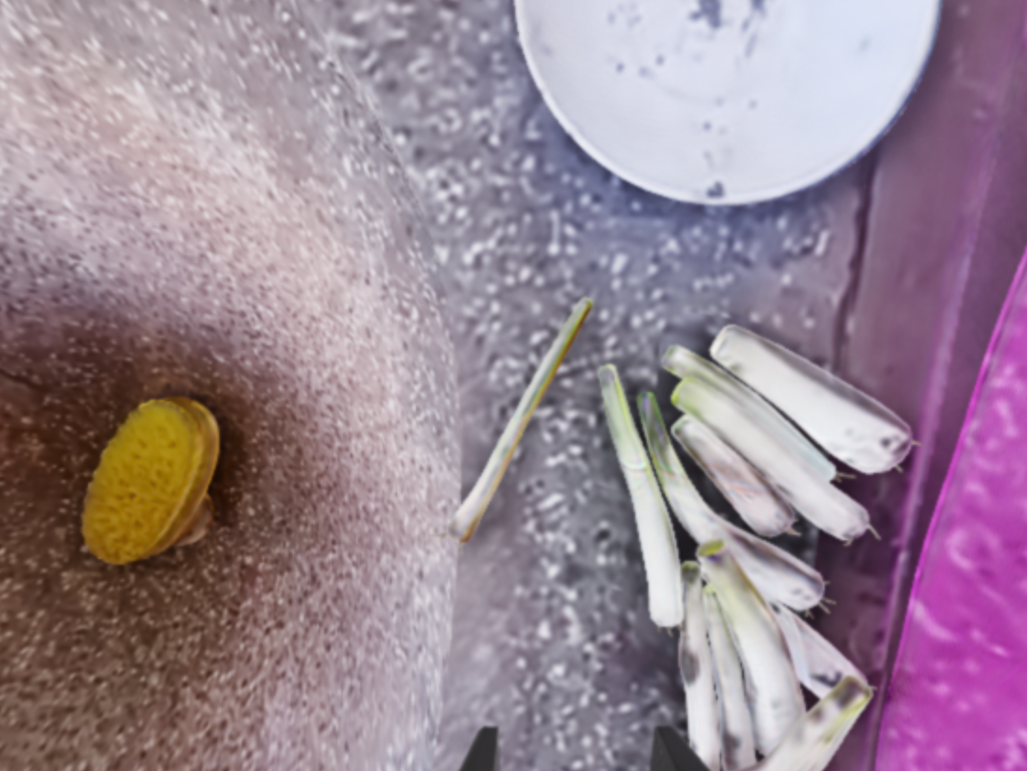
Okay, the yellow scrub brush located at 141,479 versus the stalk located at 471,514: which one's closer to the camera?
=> The stalk.
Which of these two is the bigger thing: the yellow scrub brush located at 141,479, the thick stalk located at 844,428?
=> The yellow scrub brush.
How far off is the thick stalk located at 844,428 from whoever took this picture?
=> 13 cm.
